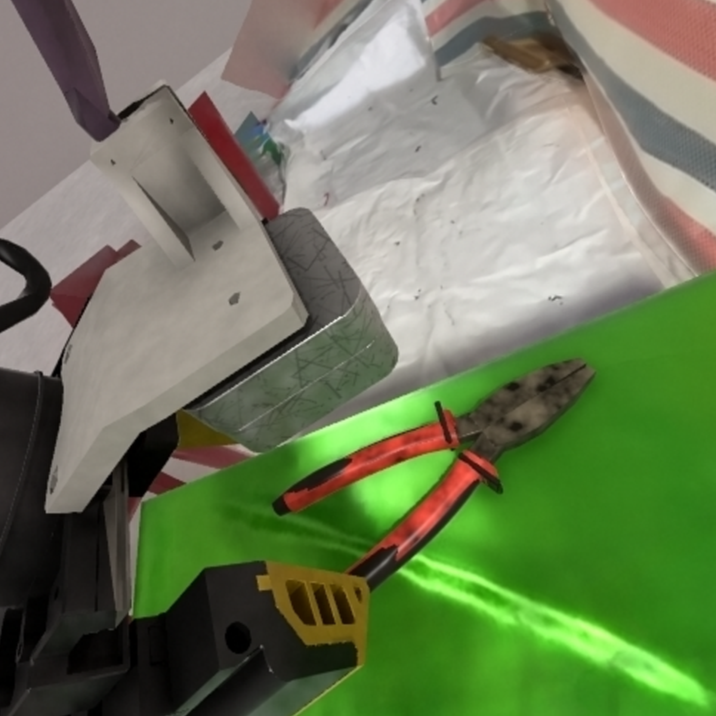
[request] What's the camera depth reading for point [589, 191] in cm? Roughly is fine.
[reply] Maybe 78 cm.
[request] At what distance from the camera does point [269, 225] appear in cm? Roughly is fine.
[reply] The camera is 10 cm from point [269, 225].
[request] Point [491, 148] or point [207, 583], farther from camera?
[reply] Point [491, 148] is the more distant one.
